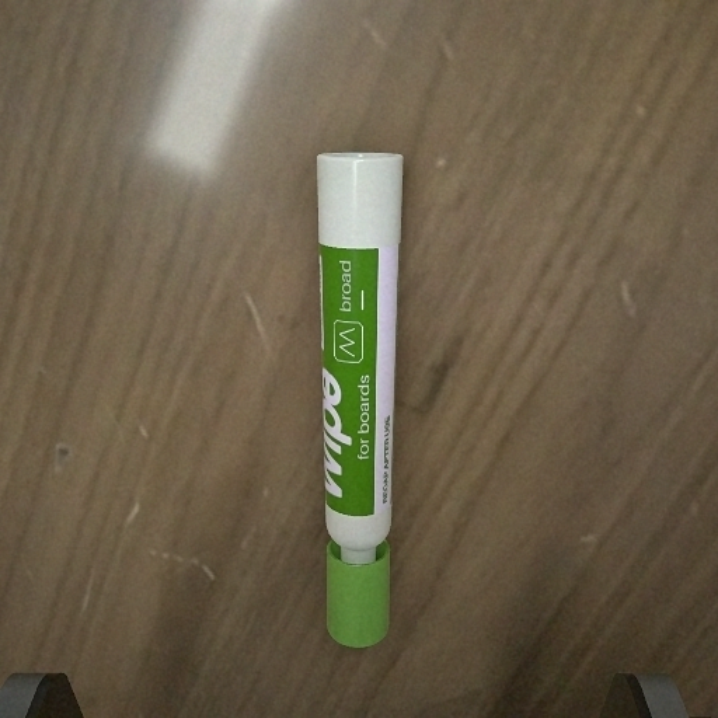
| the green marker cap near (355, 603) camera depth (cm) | 17.6 |
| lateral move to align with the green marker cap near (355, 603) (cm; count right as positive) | 0.2 |
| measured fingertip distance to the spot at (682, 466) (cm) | 11.3 |
